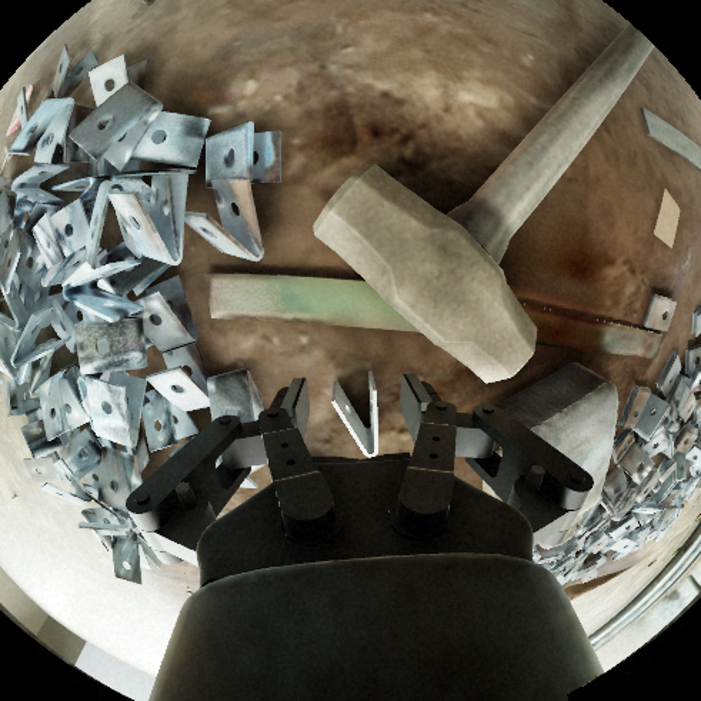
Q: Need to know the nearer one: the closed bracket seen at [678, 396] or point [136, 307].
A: Point [136, 307]
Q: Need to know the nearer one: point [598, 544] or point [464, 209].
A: Point [464, 209]
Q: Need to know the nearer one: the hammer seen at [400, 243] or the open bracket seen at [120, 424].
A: The hammer
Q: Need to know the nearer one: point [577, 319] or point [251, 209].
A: Point [251, 209]
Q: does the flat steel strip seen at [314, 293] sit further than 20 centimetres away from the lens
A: No
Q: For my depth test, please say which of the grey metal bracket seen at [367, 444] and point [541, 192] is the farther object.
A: The grey metal bracket seen at [367, 444]
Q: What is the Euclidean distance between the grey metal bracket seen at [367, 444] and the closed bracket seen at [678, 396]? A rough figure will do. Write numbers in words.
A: Thirty-three centimetres
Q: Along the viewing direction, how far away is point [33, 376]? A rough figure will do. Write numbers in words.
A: Thirteen centimetres
